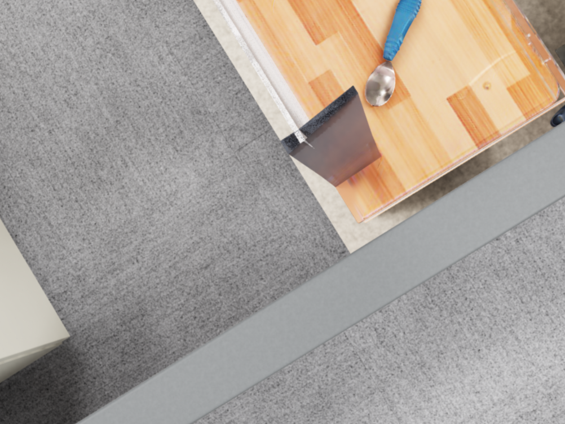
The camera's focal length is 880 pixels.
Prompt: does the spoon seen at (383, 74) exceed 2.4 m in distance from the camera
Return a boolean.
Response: False

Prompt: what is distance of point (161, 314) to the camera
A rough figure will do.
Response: About 1.6 m.

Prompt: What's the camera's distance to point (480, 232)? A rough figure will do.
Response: About 0.8 m.

